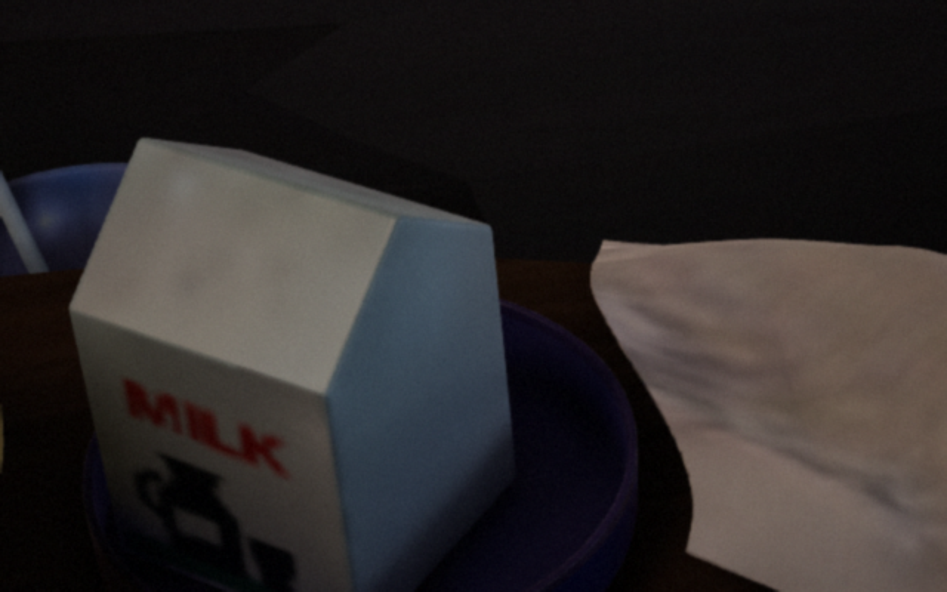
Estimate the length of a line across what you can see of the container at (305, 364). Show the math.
True size ≈ 7.0 cm
Edges: (81, 364), (505, 364)
Size in pixels = 505 − 81 = 424 px
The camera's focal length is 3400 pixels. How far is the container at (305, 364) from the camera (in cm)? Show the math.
Distance from the camera = focal length × true size / size in pixels = 3400 × 7.0 / 424 = 56.1 cm
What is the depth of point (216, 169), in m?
0.538
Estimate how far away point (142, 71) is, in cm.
151.6
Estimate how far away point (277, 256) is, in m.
0.529
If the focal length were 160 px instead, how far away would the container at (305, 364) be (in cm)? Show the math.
Distance from the camera = focal length × true size / size in pixels = 160 × 7.0 / 424 = 2.6 cm
